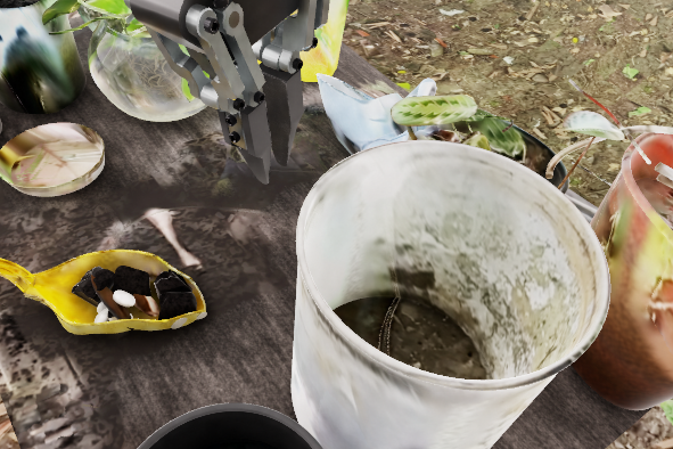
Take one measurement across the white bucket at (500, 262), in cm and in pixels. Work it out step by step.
Real span ≈ 17.4 cm
Edges: (308, 194), (527, 406)
Span in the image = sqrt((527 - 308)^2 + (406 - 194)^2) = 305 px
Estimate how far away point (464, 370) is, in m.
0.461
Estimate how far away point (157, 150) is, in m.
0.631
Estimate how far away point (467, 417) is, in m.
0.279
